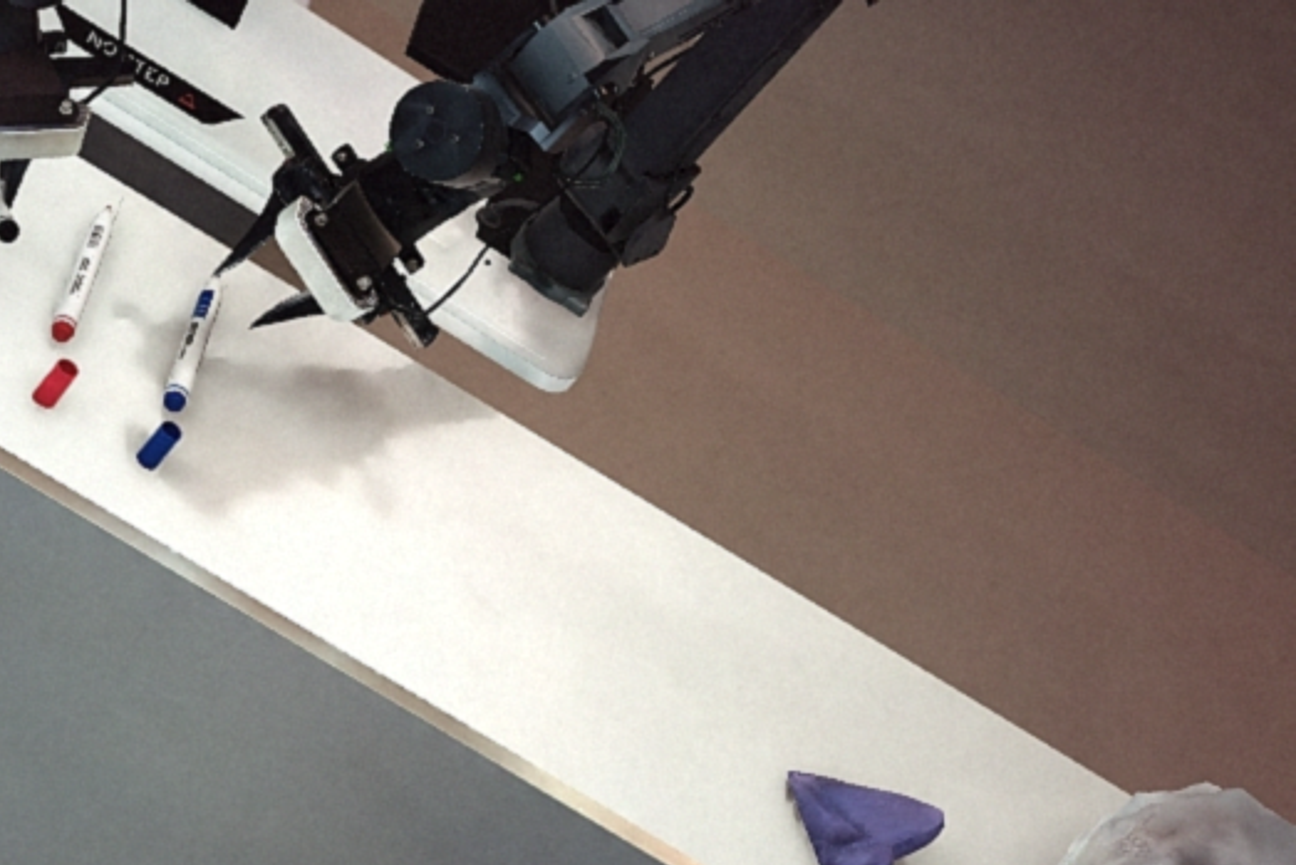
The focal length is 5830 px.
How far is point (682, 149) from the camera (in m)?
3.735
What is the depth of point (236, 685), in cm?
299.6
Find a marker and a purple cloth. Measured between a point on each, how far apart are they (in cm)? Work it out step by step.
Marker: pixel (206, 308), depth ~ 363.7 cm
Purple cloth: pixel (838, 829), depth ~ 364.2 cm
Difference in the image plane ~ 51.1 cm
Depth difference = 364.2 - 363.7 = 0.5 cm
Distance = sqrt(difference in the image plane**2 + depth difference**2) = sqrt(51.1**2 + 0.5**2) = 51.1 cm
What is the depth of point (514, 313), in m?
3.828
